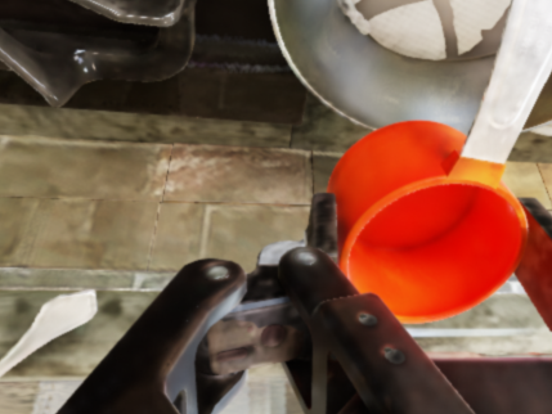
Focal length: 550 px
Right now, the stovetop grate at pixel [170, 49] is 16.8cm from the gripper tips.
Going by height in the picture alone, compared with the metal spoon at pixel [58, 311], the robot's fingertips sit higher.
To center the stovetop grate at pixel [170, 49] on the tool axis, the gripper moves 10.5cm left and 3.5cm up.
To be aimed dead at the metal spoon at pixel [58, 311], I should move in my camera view down.
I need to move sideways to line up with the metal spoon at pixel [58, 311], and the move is 12.5cm left.
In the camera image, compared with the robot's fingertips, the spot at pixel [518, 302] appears lower.
